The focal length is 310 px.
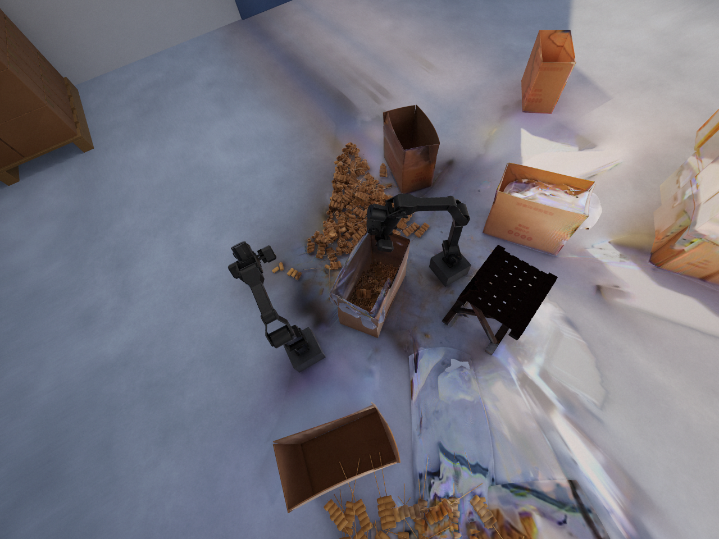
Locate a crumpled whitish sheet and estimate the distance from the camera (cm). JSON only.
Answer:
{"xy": [436, 433], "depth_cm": 128.3}

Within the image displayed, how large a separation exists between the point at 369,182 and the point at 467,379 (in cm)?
124.4

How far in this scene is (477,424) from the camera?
50.67 inches

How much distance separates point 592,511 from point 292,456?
1.096m

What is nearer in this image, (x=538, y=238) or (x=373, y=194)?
(x=538, y=238)

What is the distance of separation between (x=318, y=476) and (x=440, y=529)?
484 mm

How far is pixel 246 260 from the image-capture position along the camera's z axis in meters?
1.125

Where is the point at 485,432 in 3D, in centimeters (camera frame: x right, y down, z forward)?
(50.7, 65.9, 126.4)

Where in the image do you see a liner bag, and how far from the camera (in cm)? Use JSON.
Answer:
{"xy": [346, 281], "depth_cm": 137.8}

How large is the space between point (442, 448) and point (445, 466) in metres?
0.059

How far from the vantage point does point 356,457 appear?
127.4cm

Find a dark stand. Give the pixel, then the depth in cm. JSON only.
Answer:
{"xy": [519, 315], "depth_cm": 117.5}

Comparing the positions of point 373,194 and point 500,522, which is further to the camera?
point 373,194

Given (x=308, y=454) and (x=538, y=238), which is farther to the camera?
(x=538, y=238)

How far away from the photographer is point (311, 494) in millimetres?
1210

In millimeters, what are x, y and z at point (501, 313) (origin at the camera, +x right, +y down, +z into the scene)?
(537, 167, 1186)

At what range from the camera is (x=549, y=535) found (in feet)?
3.583

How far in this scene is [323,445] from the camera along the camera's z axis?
130.7 centimetres

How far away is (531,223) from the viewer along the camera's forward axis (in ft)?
4.898

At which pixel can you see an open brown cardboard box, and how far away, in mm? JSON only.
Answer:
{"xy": [314, 468], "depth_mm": 1272}

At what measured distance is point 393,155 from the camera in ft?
5.943
